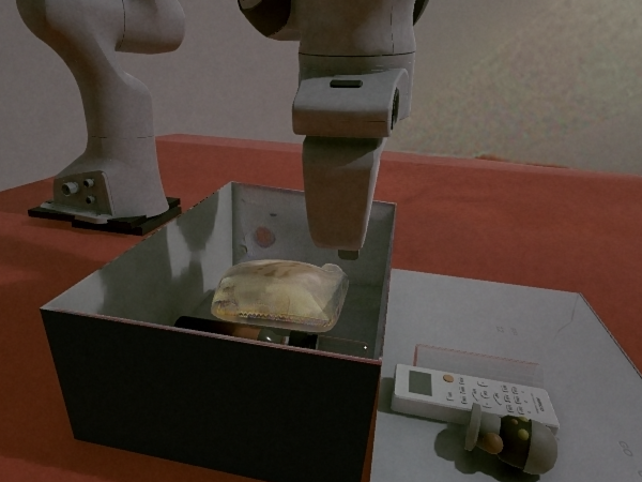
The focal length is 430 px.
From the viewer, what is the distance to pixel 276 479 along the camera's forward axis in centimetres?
31.4

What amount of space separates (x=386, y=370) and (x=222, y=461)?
0.166 meters

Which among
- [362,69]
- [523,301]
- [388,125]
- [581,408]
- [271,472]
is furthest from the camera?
[523,301]

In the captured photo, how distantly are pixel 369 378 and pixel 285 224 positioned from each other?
1.215 ft

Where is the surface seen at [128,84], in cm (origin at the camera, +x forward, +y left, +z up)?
(70.2, 31.7, 25.9)

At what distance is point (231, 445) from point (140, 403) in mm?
73

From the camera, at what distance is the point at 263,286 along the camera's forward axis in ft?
1.609

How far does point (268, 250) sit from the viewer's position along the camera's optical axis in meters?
0.625

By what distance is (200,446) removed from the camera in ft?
1.038

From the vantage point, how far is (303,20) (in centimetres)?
30.4

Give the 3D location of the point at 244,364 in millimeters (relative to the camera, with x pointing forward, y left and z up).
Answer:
(277, 49, -80)

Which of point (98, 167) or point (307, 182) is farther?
point (98, 167)

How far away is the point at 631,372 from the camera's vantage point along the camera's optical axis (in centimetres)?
41.8

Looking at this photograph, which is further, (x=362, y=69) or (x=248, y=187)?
(x=248, y=187)

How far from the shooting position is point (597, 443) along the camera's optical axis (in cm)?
33.5

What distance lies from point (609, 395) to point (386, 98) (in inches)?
13.35

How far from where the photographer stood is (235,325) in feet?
1.522
